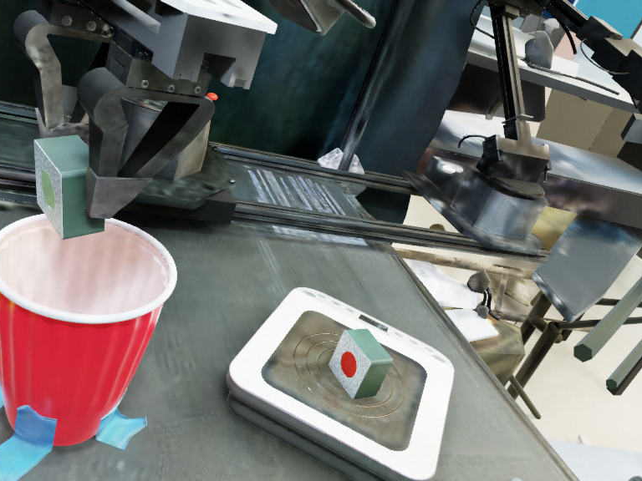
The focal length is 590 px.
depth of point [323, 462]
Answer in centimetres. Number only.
40.1
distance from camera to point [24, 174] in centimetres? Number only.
56.4
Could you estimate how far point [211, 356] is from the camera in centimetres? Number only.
46.0
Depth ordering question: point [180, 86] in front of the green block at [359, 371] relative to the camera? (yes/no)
yes
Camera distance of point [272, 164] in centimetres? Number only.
85.5
